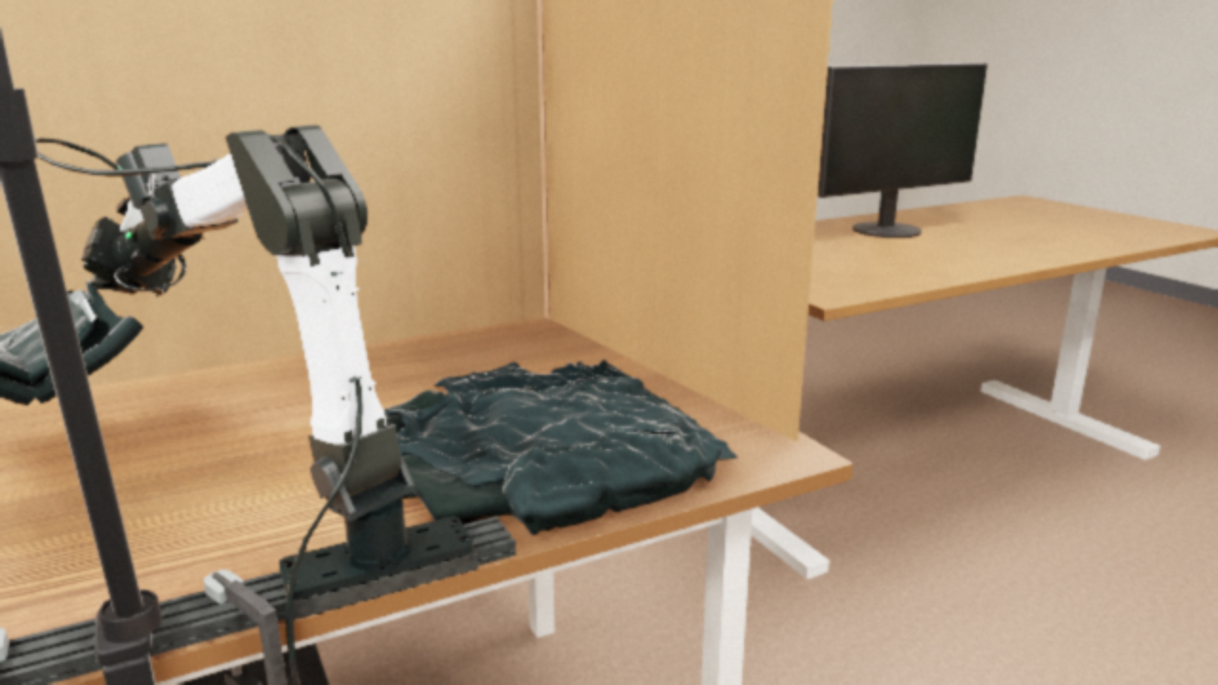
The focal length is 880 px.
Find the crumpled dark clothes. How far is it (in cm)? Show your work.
Pixel: (566, 478)
Endpoints: (421, 500), (715, 465)
Apparent span = √((715 - 421)² + (500 - 465)²) = 296 px
Actual span ≈ 37.8 cm
Distance = focal length · actual span / apparent span = 880 · 37.8 / 296 = 112.4 cm
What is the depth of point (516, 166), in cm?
172.5
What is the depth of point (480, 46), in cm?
162.3
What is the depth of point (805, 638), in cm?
200.9
